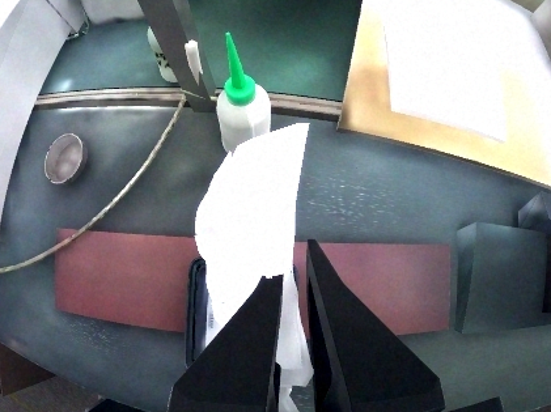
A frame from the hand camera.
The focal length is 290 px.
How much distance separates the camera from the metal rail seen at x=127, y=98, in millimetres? It's about 371 millimetres away.
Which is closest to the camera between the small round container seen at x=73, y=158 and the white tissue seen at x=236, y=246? Closer: the white tissue
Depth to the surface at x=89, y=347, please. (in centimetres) Estimated at 30.9 centimetres.
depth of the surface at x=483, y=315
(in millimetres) Estimated at 293 millimetres.
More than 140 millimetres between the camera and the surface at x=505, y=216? Yep
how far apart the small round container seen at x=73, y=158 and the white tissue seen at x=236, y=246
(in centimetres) About 38.6 centimetres.
